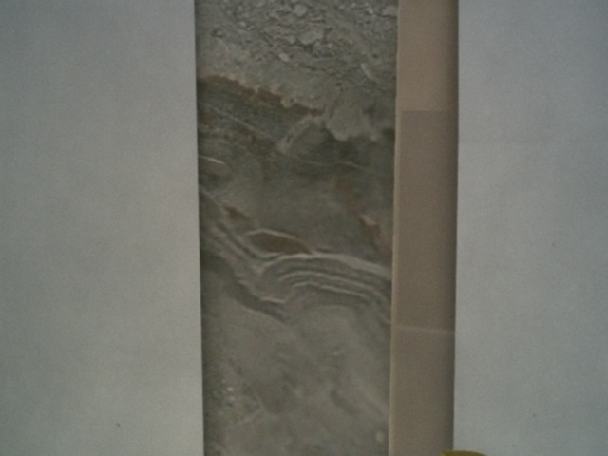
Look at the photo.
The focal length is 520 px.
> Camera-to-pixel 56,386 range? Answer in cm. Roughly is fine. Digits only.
13
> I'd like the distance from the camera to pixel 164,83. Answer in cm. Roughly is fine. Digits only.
14
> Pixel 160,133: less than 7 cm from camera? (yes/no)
No.
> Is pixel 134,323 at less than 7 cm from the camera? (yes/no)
No.
